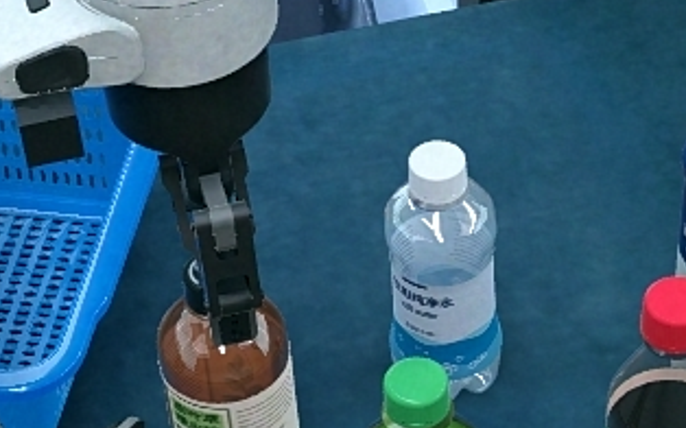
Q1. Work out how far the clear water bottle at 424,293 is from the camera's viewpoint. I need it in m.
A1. Roughly 1.34m

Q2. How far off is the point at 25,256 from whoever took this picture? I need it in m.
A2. Roughly 1.50m

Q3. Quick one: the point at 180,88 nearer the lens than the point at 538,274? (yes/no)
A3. Yes

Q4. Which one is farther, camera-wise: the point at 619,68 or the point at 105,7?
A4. The point at 619,68

